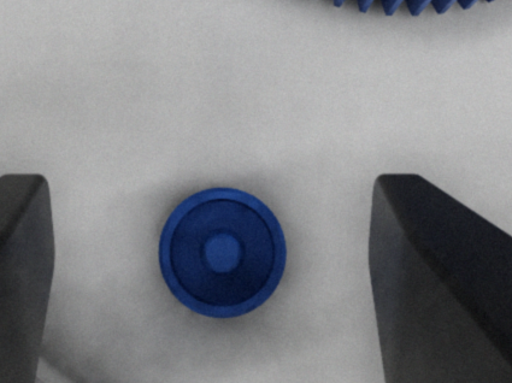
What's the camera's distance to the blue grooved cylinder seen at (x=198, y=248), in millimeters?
about 90 millimeters
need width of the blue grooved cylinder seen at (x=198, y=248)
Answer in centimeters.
about 1.3 centimeters
